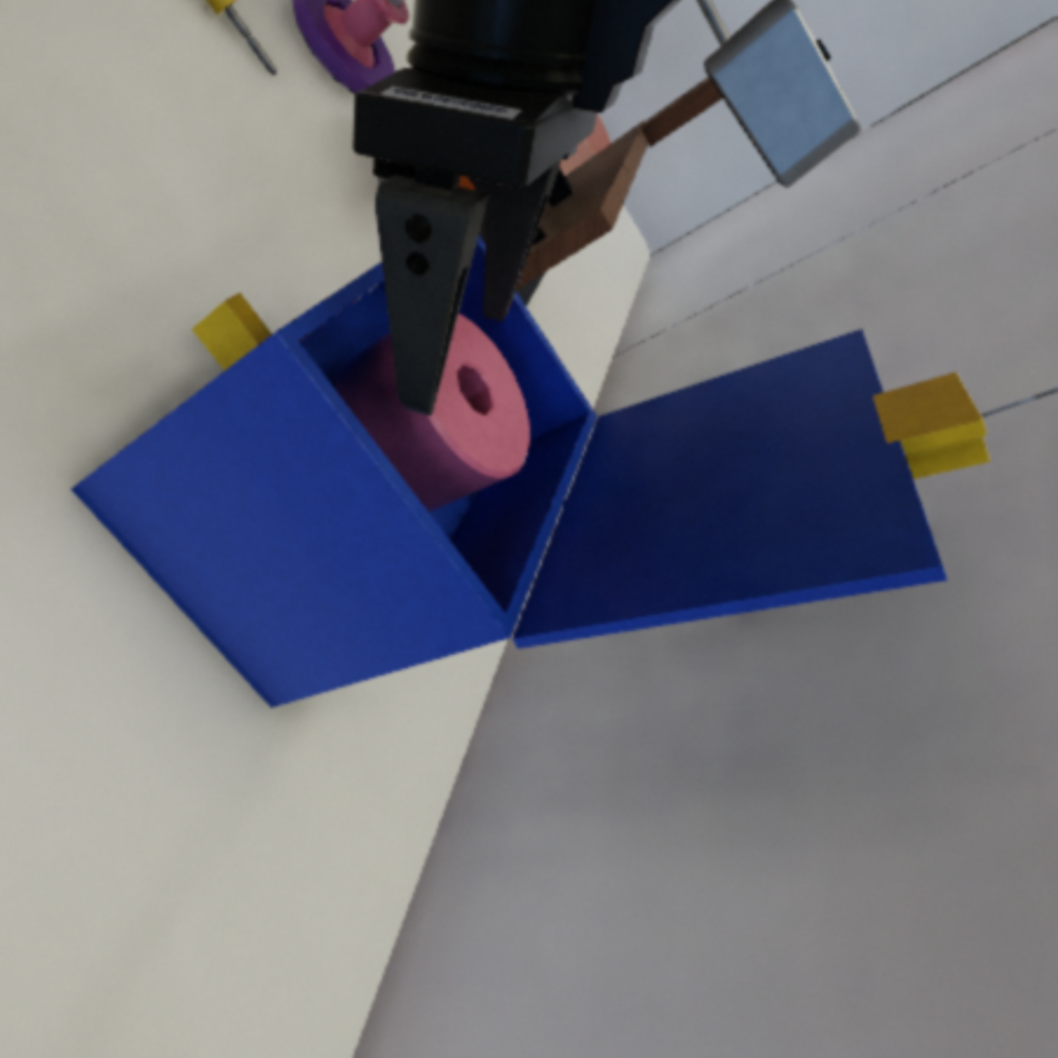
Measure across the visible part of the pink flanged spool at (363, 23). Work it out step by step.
Real size ≈ 5.0 cm
Edges: (340, 44), (389, 2)
Size in pixels = √((389 − 340)² + (44 − 2)²) = 65 px
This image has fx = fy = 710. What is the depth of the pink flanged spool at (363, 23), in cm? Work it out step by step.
Distance from the camera = focal length × real size / size in pixels = 710 × 5.0 / 65 = 54.6 cm
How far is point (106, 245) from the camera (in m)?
0.34
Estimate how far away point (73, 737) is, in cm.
24.7
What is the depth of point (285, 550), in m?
0.25
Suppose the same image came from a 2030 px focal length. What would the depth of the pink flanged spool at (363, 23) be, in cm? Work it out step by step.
Distance from the camera = focal length × real size / size in pixels = 2030 × 5.0 / 65 = 156.2 cm
